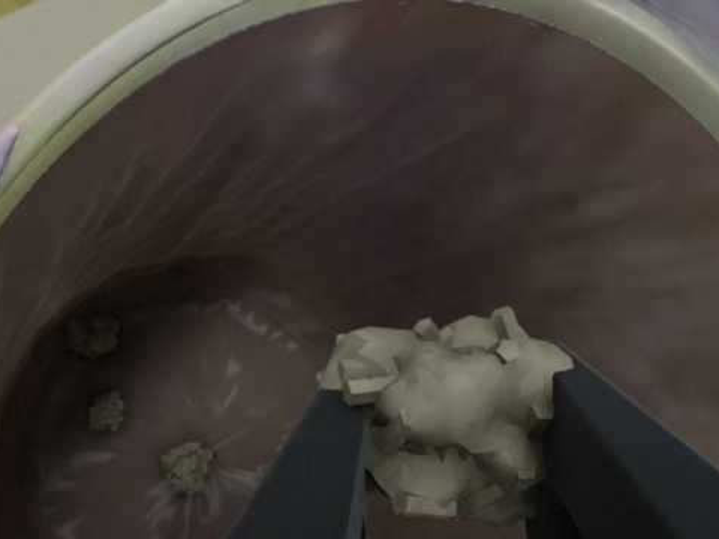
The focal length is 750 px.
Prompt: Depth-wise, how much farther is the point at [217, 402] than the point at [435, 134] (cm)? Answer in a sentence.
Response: Seen from the camera, the point at [217, 402] lies further off than the point at [435, 134] by about 18.3 cm.

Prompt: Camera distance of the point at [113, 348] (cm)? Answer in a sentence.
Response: From the lens, the point at [113, 348] is about 39.0 cm away.

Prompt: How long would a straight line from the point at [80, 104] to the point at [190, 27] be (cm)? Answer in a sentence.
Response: From the point at [80, 104] to the point at [190, 27] it is 2.4 cm.

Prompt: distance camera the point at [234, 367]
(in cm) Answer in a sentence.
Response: The point at [234, 367] appears at a camera distance of 42.8 cm.

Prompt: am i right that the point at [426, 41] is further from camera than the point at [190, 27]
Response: yes

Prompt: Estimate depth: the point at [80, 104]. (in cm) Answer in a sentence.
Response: The point at [80, 104] lies at roughly 12.0 cm from the camera.

